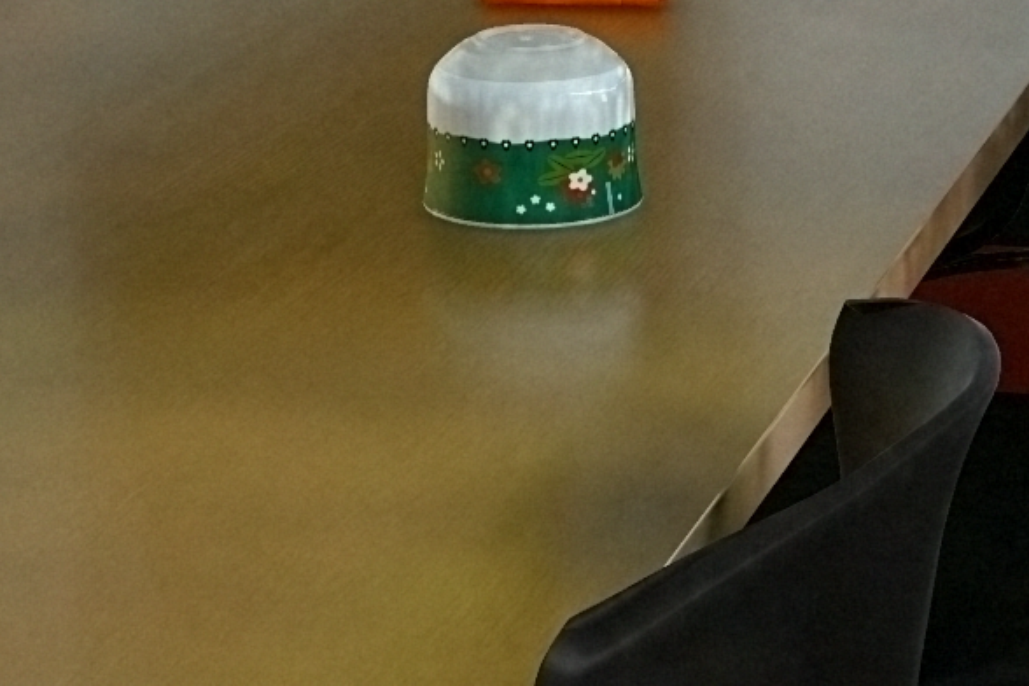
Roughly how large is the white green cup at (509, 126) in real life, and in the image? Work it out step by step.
Actual span ≈ 11.1 cm
Opposite edges: (427, 126), (635, 126)
Span in the image = 635 - 427 = 208 px
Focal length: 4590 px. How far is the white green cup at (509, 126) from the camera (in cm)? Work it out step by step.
Distance = focal length · actual span / span in the image = 4590 · 11.1 / 208 = 244.9 cm
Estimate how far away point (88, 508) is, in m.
1.967
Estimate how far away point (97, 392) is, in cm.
213.7
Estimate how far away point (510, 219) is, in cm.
241.7
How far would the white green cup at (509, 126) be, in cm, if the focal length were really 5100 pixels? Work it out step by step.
Distance = focal length · actual span / span in the image = 5100 · 11.1 / 208 = 272.2 cm
